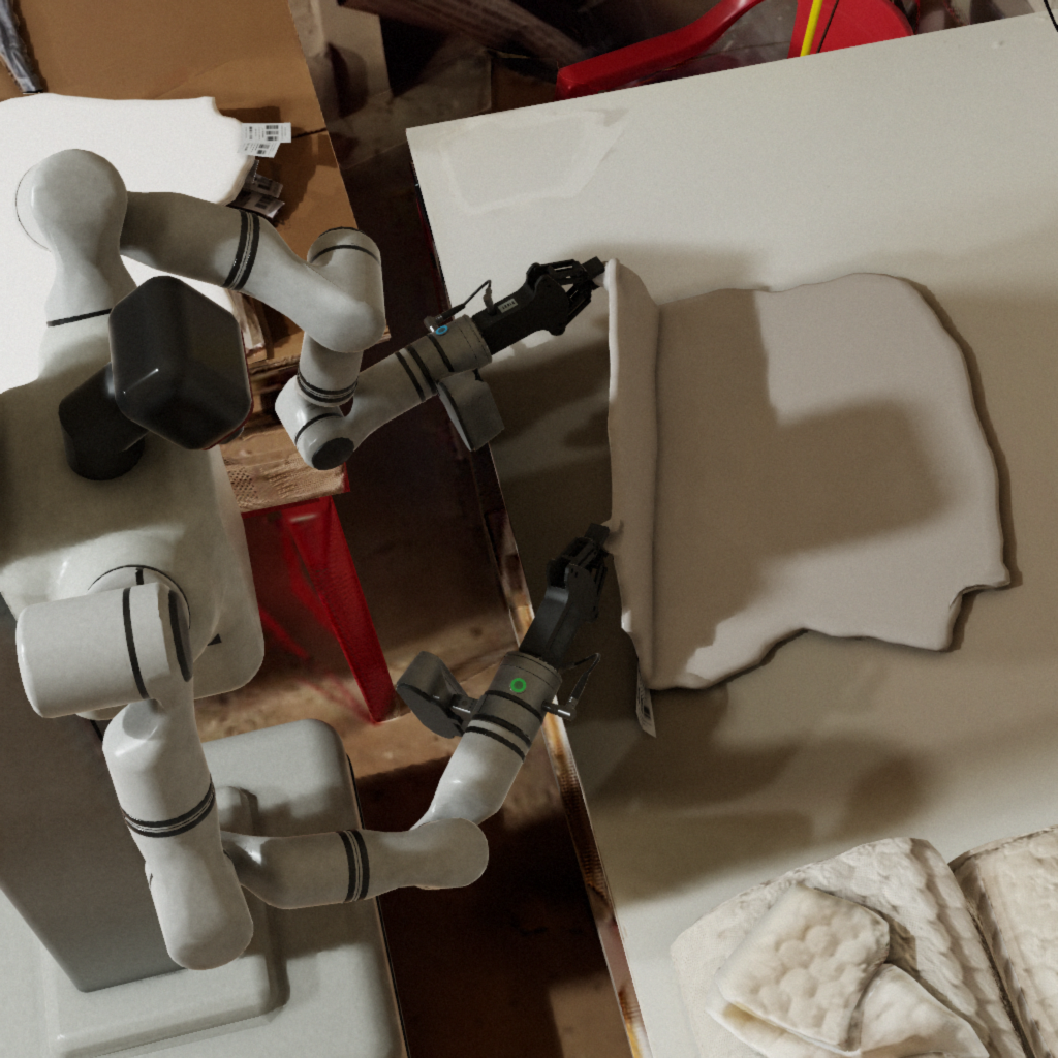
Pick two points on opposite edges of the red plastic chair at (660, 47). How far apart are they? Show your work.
Actual size ≈ 30.4 cm
Edges: (554, 93), (746, 11)
Apparent size = √((746 − 554)² + (93 − 11)²) = 209 px
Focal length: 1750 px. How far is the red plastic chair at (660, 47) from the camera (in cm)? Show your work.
Distance = focal length × actual size ÷ apparent size = 1750 × 30.4 ÷ 209 = 254.5 cm
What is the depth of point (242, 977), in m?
2.051
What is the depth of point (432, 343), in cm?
174.8
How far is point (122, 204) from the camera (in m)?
1.446
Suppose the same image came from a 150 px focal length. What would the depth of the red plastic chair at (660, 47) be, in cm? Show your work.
Distance = focal length × actual size ÷ apparent size = 150 × 30.4 ÷ 209 = 21.8 cm
